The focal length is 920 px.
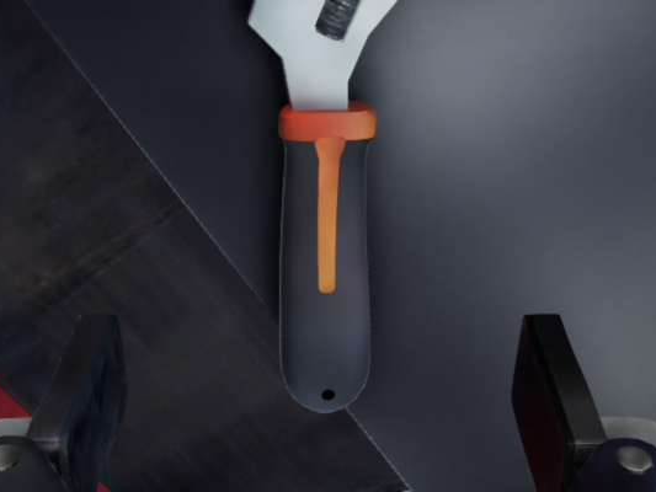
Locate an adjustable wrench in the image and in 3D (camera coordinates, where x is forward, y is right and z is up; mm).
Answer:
[326,127], at (228, 0, 29)

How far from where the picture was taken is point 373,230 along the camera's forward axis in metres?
0.26

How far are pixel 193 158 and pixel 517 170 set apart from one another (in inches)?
3.50

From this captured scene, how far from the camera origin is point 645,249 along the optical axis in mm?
272

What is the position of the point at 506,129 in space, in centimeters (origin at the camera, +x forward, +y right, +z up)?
(24.9, 4.8, 3.1)

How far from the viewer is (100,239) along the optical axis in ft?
3.57

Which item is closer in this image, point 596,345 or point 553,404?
point 553,404

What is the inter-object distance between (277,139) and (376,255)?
0.04 meters

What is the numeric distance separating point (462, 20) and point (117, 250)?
2.992 feet

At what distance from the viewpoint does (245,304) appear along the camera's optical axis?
3.788 feet

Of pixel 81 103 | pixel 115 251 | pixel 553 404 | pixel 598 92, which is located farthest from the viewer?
pixel 115 251

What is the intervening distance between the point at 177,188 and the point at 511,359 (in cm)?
11.5

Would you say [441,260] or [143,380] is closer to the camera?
[441,260]

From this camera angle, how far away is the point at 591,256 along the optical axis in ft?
0.89

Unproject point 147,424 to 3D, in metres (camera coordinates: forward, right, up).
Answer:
(1.218, -0.239, -0.237)

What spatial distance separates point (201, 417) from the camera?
48.19 inches

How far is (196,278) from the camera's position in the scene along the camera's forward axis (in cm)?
112.9

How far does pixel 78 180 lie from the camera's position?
1.05 metres
